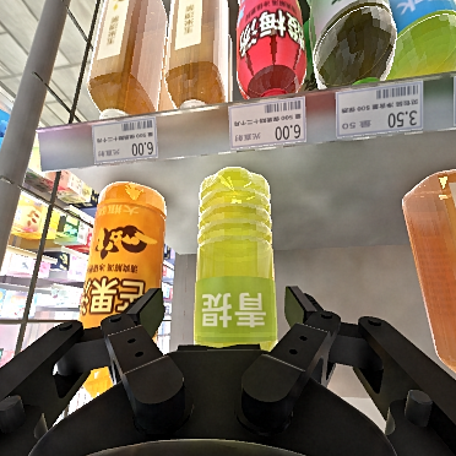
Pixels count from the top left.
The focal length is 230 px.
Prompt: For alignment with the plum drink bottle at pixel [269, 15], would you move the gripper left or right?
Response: Right

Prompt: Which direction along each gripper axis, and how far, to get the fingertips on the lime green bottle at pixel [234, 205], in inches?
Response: Right by 0.3 inches, up by 2.4 inches, forward by 1.4 inches

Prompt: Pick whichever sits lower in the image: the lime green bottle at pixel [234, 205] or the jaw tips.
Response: The jaw tips

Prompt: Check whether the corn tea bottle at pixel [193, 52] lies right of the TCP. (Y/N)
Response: N

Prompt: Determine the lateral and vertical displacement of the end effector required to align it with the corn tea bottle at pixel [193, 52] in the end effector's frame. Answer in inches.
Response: Left by 1.1 inches, up by 7.5 inches

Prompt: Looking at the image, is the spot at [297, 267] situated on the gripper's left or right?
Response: Right

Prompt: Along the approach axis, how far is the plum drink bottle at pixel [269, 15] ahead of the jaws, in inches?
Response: 3.5 inches

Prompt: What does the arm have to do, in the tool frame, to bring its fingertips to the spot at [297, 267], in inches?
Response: Right by 4.8 inches, down by 2.0 inches, forward by 9.5 inches

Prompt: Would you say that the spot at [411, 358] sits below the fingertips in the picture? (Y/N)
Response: Y

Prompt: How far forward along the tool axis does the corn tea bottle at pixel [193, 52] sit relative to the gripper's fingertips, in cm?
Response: 9.5 centimetres

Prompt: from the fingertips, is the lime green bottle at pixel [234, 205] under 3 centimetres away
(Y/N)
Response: N

